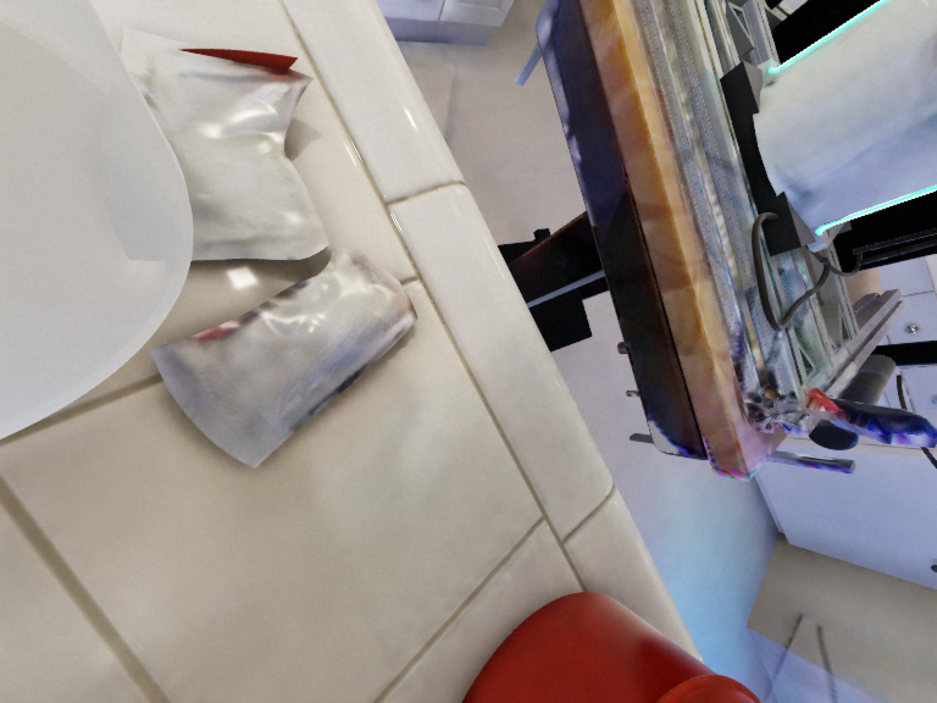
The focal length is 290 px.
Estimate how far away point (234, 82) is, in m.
0.09
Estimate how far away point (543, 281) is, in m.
0.46
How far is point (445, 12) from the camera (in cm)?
115.6
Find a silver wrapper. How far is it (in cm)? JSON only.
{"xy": [239, 116], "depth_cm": 8.5}
